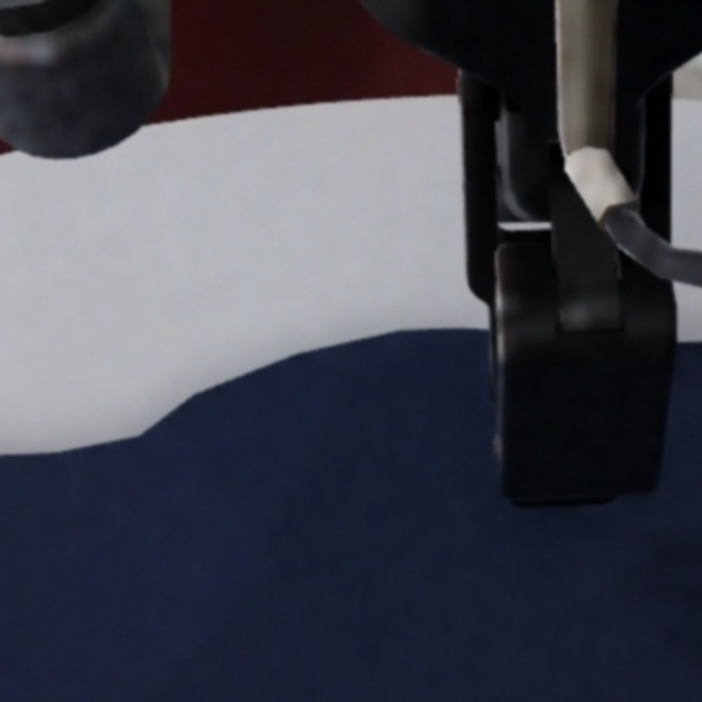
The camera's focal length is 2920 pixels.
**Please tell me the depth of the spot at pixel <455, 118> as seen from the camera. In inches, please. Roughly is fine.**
25

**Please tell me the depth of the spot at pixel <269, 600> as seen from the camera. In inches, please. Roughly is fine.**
22

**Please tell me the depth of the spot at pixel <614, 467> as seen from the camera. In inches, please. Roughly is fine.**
19

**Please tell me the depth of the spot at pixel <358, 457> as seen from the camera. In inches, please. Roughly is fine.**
23

